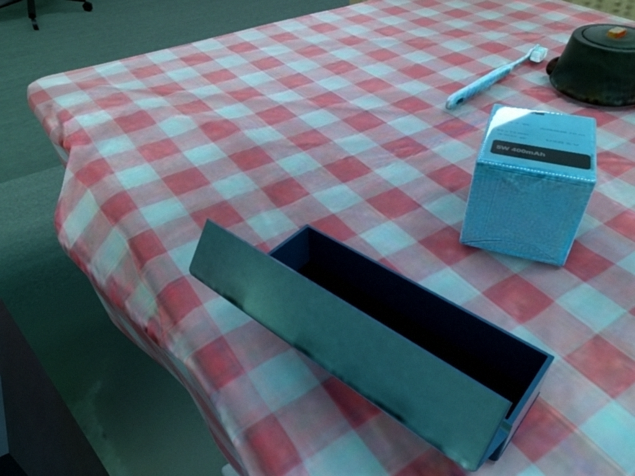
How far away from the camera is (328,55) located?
63.4 cm

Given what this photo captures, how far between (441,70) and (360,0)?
40.76 inches

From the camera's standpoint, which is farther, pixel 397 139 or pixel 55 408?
pixel 397 139

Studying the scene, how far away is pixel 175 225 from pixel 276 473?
20.7cm

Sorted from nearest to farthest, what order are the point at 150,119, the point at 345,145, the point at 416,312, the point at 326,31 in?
the point at 416,312 → the point at 345,145 → the point at 150,119 → the point at 326,31

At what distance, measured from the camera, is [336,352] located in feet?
0.707

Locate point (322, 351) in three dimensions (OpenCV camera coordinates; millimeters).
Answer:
(2, 48, 219)

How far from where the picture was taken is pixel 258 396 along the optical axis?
0.279 m

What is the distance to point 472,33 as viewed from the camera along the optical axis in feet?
2.223

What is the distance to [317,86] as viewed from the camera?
56.8 cm

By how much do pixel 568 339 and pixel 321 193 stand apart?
206 mm

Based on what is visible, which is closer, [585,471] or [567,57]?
[585,471]

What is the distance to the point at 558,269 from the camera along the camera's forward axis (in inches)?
13.64

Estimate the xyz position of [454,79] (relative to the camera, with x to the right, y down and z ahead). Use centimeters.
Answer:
(15.1, -17.4, 57.4)

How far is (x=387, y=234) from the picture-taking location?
14.88 inches

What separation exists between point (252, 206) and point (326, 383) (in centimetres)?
17.1

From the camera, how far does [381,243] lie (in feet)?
1.215
